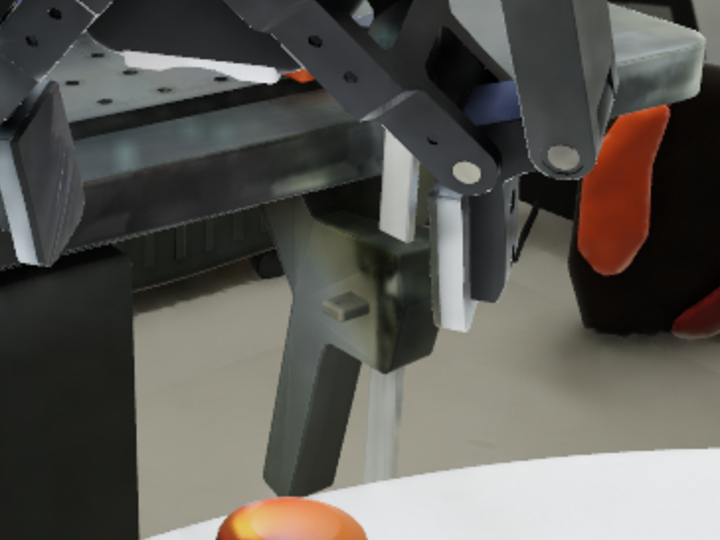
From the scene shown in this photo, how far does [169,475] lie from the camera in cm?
206.3

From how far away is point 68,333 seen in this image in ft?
2.28

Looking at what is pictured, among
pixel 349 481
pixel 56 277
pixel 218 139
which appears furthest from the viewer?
pixel 349 481

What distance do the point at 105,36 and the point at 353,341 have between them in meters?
0.37

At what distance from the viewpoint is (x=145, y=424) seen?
7.127 feet

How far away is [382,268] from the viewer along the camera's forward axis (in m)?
0.66

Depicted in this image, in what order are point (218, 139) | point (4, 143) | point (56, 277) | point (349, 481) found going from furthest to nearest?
point (349, 481)
point (56, 277)
point (218, 139)
point (4, 143)

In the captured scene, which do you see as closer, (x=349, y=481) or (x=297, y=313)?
(x=297, y=313)

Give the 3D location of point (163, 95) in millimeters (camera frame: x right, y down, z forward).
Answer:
(-74, -65, 658)

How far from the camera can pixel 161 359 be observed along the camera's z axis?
7.658 feet

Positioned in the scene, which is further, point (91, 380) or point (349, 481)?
point (349, 481)

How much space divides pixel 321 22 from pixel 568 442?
6.247 feet

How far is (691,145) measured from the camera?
2175mm

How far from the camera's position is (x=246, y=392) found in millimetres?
2258

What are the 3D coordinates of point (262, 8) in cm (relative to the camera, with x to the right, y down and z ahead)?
(-1.7, -4.5, 30.4)

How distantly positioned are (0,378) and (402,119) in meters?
0.40

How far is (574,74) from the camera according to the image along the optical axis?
0.30m

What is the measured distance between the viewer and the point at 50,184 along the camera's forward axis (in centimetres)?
37.0

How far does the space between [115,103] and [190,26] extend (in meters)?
0.33

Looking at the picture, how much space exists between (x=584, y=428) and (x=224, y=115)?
1.60 m

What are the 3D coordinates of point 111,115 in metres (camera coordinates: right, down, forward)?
(-0.090, -0.056, 0.638)

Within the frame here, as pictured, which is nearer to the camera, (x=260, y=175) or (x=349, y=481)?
(x=260, y=175)

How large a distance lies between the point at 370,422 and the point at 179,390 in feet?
5.14
